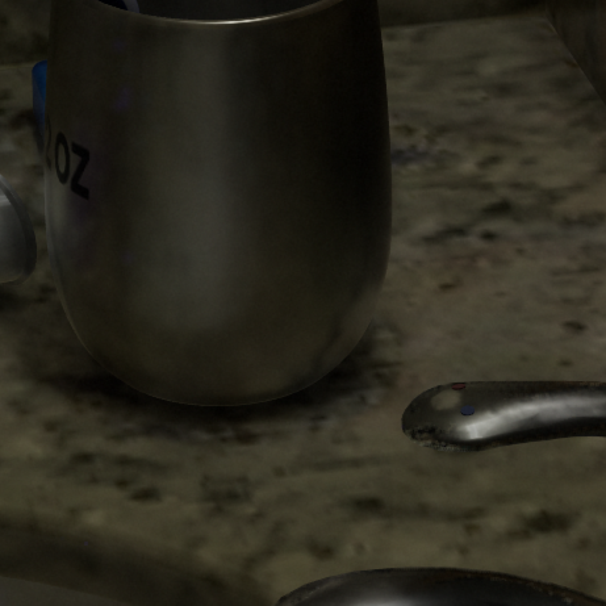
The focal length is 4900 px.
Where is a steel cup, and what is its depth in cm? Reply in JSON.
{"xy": [162, 138], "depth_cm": 117.9}
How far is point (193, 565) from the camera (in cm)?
115.8
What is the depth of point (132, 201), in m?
1.19
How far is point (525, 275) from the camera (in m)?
1.29
